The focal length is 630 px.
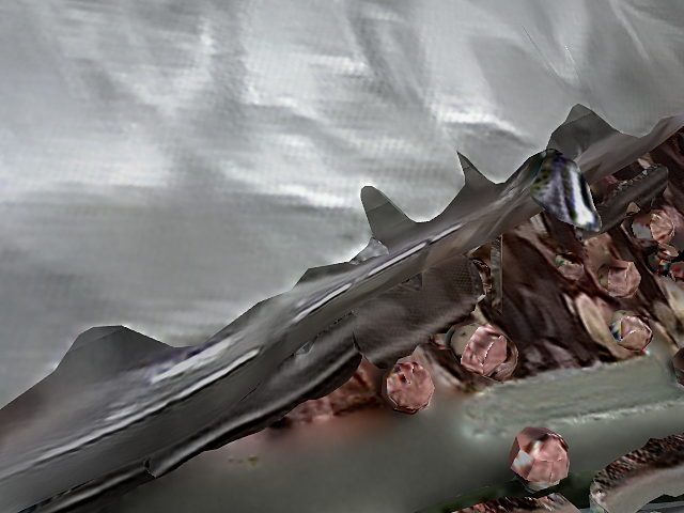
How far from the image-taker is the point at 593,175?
0.811 ft

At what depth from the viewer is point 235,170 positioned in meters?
0.106

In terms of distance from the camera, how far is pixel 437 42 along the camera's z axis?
134 mm

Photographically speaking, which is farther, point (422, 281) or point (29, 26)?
point (422, 281)

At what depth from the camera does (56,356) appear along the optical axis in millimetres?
89

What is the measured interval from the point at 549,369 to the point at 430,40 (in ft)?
0.506

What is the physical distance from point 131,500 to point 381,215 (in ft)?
0.357

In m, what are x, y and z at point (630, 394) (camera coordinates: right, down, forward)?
(0.113, 0.054, 0.246)

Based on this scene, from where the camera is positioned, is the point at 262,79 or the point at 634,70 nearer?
the point at 262,79

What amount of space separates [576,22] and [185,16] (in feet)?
0.309

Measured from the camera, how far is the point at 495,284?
0.212 metres

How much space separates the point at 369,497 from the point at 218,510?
0.154 feet

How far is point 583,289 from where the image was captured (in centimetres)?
26.9

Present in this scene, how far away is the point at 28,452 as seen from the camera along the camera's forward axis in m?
0.125

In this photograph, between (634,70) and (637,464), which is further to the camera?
(637,464)

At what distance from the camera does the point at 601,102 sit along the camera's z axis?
0.481 ft

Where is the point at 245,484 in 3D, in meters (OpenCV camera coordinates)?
(-0.029, 0.069, 0.191)

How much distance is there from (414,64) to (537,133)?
1.21 inches

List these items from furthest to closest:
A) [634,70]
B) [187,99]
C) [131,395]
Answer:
[634,70]
[131,395]
[187,99]

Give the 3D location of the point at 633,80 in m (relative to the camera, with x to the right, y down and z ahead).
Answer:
(0.071, -0.043, 0.153)

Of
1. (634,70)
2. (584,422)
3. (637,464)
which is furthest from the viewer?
(584,422)

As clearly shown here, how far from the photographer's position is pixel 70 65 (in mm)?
107

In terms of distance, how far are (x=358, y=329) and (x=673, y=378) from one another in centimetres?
14.7
